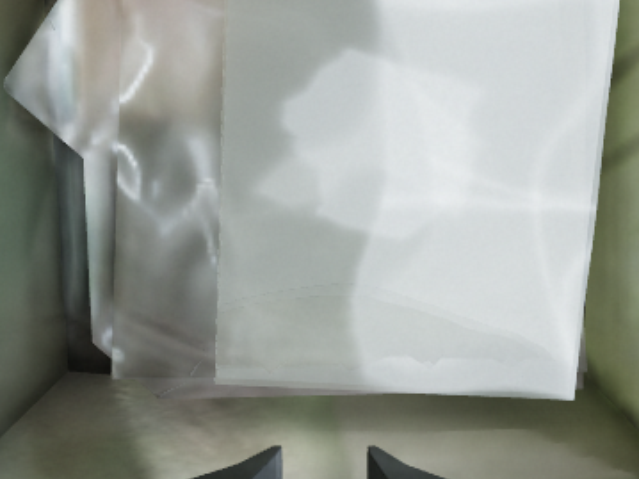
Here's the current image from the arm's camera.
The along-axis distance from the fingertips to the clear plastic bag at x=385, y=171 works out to 2.6 cm.
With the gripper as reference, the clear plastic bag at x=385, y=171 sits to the right.
